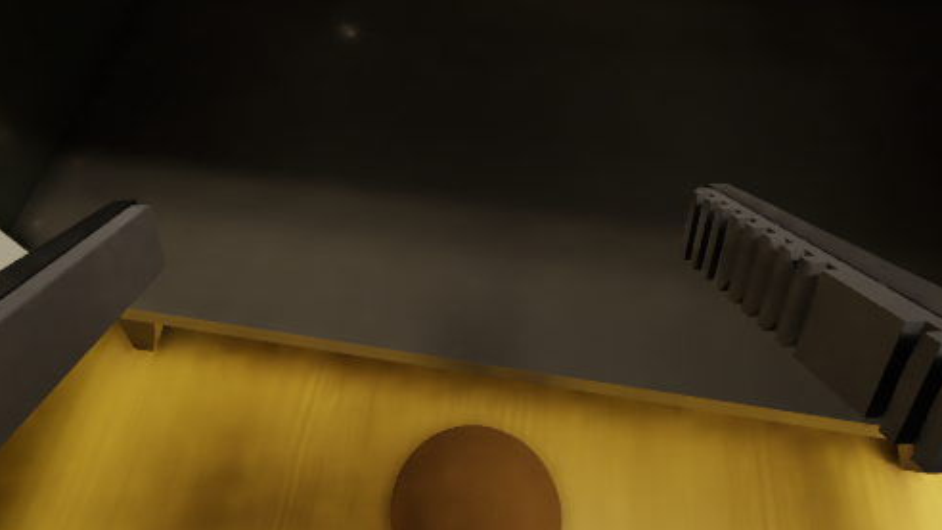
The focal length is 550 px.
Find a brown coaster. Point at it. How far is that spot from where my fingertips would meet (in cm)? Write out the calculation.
Where the fingertips would meet: at (425, 225), depth ≈ 9.6 cm
Brown coaster: at (477, 511), depth ≈ 31.0 cm
Forward = object depth - fingertip depth = 31.0 - 9.6 = 21.4 cm
Right of the fingertips ≈ 3.1 cm
Down from the fingertips ≈ 13.6 cm
Straight-line distance = √(forward² + right² + down²) = √(21.4² + 3.1² + 13.6²) = 25.5 cm
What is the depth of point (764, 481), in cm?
32.2
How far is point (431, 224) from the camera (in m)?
0.26
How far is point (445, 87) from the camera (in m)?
0.29
